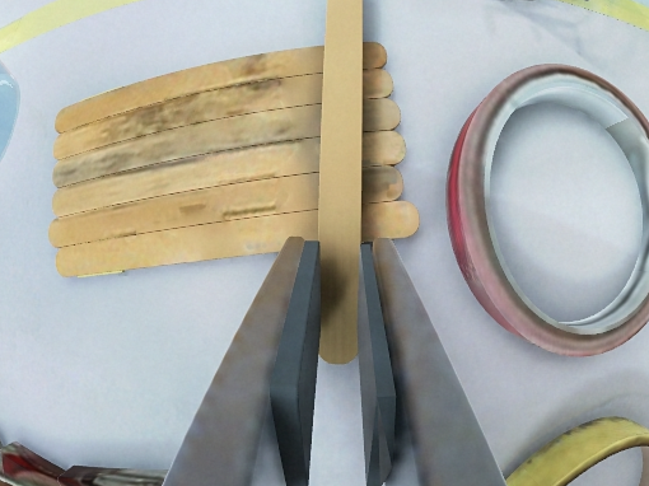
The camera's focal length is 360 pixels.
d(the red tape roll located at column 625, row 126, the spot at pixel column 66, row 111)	7.3 inches
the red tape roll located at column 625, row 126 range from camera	3.3 inches
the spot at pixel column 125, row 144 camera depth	3.8 inches
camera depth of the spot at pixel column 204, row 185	3.7 inches
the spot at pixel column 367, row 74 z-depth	3.7 inches
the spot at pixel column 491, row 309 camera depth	3.3 inches
